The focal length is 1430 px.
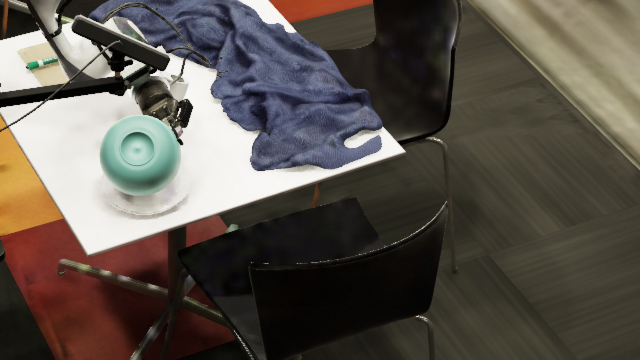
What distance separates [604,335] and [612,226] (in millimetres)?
441

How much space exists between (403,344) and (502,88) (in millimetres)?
1190

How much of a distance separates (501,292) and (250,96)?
3.468 feet

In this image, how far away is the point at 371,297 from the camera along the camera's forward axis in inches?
116.73

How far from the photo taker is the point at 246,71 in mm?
3256

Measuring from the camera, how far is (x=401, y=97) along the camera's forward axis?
3.74 metres

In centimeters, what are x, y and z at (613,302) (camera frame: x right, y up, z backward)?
(80.1, -33.4, -388.8)

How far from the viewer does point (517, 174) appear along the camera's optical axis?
4.26 m

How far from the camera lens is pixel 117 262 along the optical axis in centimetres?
385.6

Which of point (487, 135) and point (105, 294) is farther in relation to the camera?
point (487, 135)

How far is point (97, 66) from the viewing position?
3.03m

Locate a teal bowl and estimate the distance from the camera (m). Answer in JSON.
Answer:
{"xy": [127, 144], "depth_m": 2.883}

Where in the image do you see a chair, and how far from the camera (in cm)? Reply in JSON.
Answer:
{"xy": [266, 296], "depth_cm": 284.2}

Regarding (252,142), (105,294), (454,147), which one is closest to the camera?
(252,142)

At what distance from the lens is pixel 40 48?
3346 millimetres

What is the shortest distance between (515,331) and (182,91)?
1.22 meters

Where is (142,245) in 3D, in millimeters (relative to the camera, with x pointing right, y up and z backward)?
(-487, -180, -3912)

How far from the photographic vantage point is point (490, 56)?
15.452 feet

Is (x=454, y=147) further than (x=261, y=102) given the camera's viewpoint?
Yes
